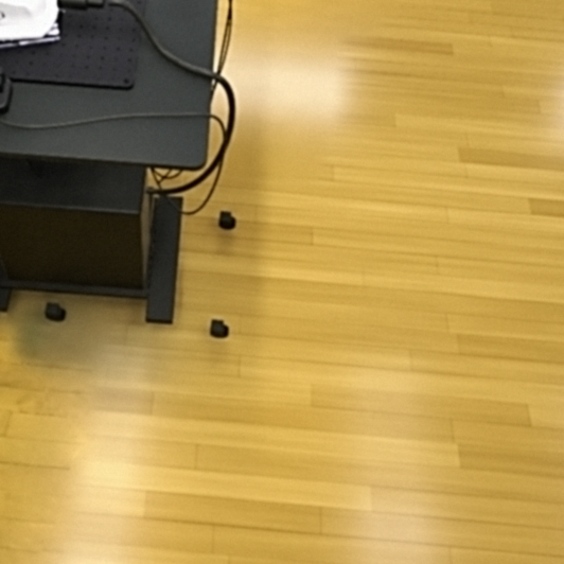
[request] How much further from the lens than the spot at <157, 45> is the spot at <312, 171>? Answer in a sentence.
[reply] The distance from the camera to the spot at <312, 171> exceeds that to the spot at <157, 45> by 0.99 m.
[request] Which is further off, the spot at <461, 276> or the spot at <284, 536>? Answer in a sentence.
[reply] Of the spot at <461, 276> and the spot at <284, 536>, the more distant from the viewpoint is the spot at <461, 276>.
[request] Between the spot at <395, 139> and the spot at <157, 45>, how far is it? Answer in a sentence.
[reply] The segment joining the spot at <157, 45> and the spot at <395, 139> has a length of 1.24 m.
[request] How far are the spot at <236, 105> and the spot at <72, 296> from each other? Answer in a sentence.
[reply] The spot at <236, 105> and the spot at <72, 296> sit about 0.82 m from each other.
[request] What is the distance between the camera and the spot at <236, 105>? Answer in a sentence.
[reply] Along the camera's viewing axis, the spot at <236, 105> is 2.36 m out.
